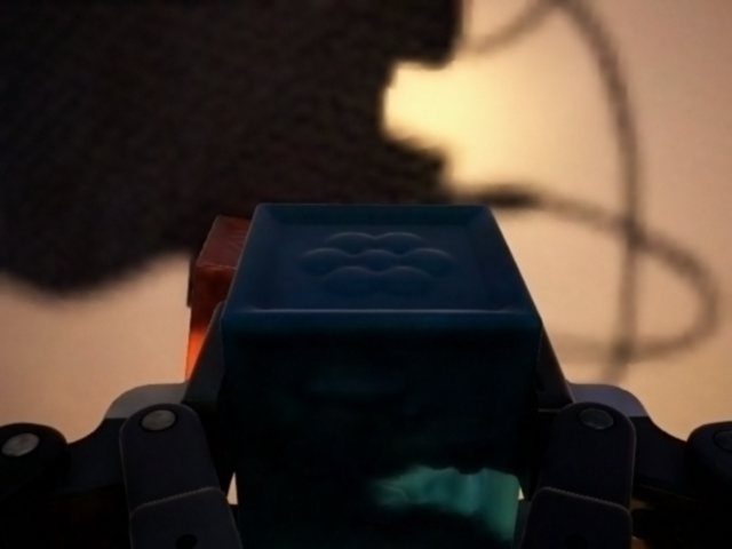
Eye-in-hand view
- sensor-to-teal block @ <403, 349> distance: 12 centimeters
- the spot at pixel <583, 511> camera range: 9 centimeters
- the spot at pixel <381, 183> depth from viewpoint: 31 centimeters
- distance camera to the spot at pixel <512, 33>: 28 centimeters
